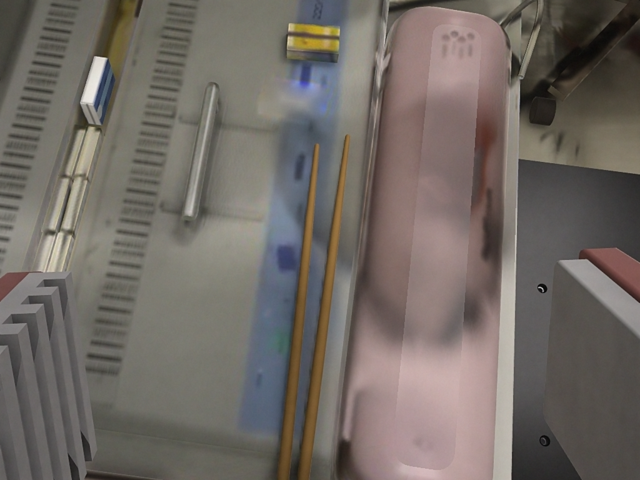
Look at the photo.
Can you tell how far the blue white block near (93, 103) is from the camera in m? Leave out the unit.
0.459
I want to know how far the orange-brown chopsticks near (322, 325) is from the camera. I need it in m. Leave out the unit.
0.404
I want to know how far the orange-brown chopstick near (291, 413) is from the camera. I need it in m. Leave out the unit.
0.384
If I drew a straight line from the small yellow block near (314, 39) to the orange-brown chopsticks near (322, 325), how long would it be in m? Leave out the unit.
0.196
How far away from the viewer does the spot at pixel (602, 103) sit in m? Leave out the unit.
1.377
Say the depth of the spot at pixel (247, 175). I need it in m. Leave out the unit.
0.444
